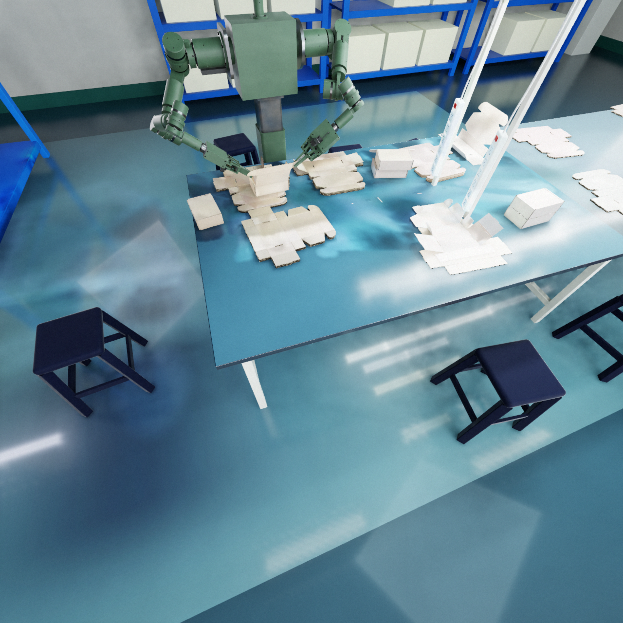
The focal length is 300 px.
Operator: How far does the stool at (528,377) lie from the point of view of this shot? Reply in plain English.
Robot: About 1.29 metres from the camera.
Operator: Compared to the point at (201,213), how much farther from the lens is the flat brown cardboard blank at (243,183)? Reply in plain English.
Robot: Just about 0.21 metres.
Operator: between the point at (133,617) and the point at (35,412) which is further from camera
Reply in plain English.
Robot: The point at (35,412) lies farther out.
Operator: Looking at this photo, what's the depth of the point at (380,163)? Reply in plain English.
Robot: 1.56 metres or so.
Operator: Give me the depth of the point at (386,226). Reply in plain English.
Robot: Close to 1.41 metres.
